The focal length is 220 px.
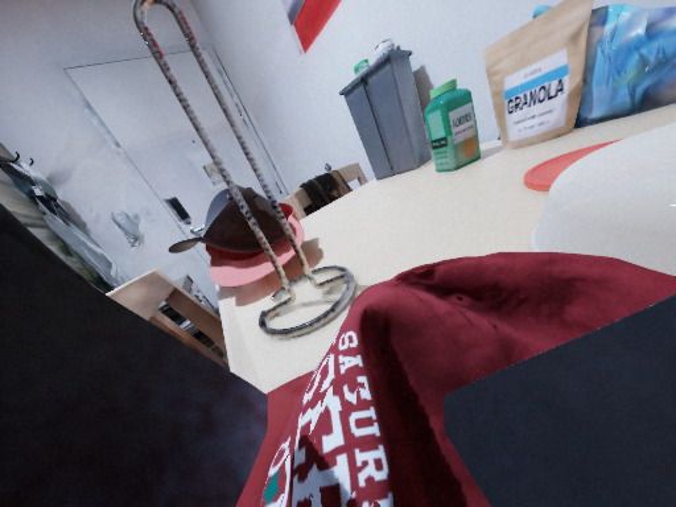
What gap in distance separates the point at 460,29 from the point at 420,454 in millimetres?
964

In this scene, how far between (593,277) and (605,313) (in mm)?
16

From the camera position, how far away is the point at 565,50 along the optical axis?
0.387 meters

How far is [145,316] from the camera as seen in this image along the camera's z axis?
0.341m

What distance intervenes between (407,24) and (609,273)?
3.292 feet

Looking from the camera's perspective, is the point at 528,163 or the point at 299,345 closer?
the point at 299,345

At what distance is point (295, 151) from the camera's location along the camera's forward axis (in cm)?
172.6

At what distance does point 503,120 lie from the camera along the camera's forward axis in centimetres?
49.0

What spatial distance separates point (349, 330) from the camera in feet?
0.275

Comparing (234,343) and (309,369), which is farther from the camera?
(234,343)

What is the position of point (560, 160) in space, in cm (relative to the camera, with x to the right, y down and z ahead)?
(33.3, -13.9, 32.2)

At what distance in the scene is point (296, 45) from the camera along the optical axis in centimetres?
113.0

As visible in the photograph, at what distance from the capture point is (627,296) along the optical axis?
0.080 metres

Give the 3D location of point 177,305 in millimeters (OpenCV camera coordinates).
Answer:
(-342, 111, 460)

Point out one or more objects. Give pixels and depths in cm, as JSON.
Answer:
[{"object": "green plastic jar", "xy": [452, 114], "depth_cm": 49.6}, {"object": "grey bin", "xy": [372, 94], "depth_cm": 73.1}, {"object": "metal stand", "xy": [141, 12], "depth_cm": 17.1}, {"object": "blue bag", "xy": [623, 32], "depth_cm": 34.6}, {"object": "brown pouch", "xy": [553, 62], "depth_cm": 40.1}]

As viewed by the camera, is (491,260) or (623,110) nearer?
(491,260)

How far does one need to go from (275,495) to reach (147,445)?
0.231 feet

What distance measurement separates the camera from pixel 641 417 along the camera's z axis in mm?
26
